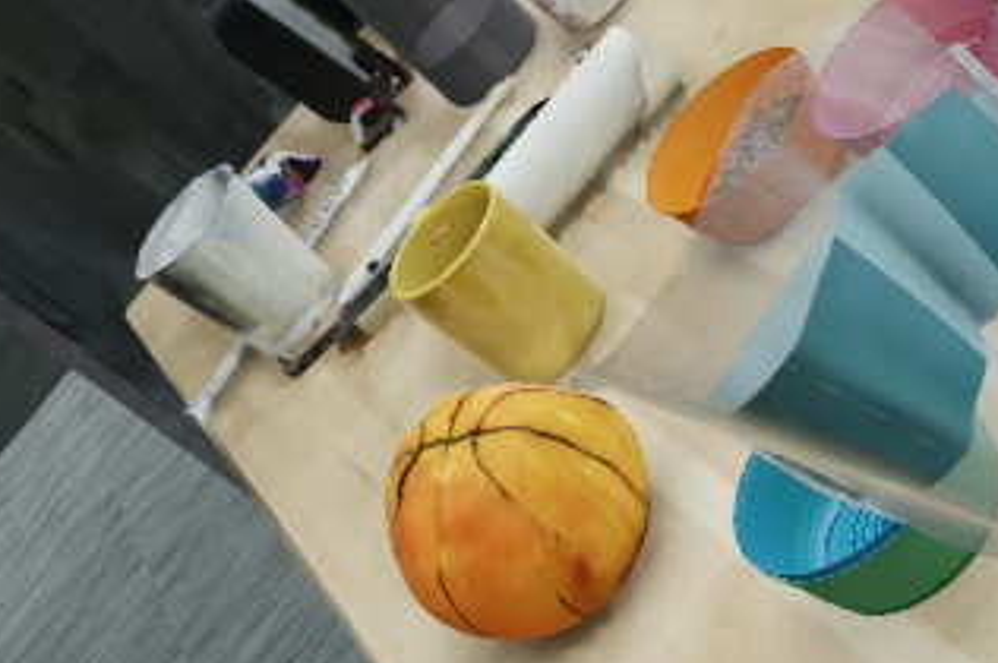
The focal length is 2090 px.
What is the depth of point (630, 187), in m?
1.31
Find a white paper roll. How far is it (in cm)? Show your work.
Pixel: (633, 80)
Edges: (549, 98), (613, 151)
Size in the image = sqrt((613 - 549)**2 + (151 - 98)**2) = 83 px
True size ~ 5.3 cm
Depth = focal length * true size / size in the image = 2090 * 5.3 / 83 = 133.5 cm
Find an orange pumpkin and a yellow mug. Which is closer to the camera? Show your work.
Orange pumpkin: pixel (529, 528), depth ~ 99.9 cm
Yellow mug: pixel (513, 310), depth ~ 119.4 cm
Compare the depths: 99.9 < 119.4
Answer: orange pumpkin
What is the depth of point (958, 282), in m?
0.66
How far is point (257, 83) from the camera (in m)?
2.12
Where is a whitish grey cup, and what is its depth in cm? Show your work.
Pixel: (273, 288)
Edges: (167, 205), (302, 340)
Size in the image = sqrt((302 - 167)**2 + (340 - 205)**2) = 191 px
True size ~ 14.8 cm
Depth = focal length * true size / size in the image = 2090 * 14.8 / 191 = 161.9 cm
